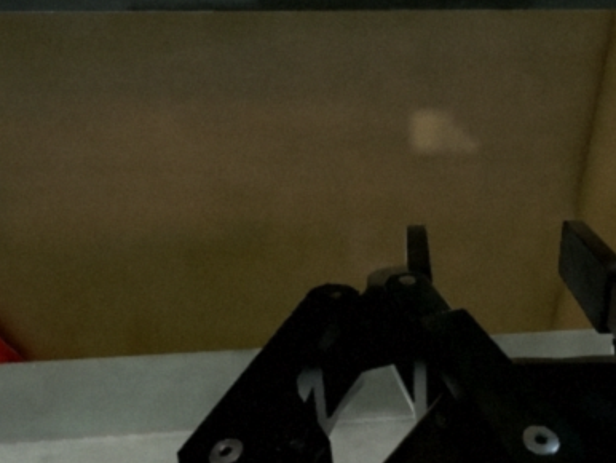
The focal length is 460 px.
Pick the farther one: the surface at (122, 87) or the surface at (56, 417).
the surface at (122, 87)
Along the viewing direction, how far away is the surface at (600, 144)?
approximately 25.6 cm
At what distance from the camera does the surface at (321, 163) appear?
approximately 29.1 cm
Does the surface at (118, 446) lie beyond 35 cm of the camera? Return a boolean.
false
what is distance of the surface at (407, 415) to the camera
approximately 15.3 cm
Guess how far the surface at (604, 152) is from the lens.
approximately 25.3 cm
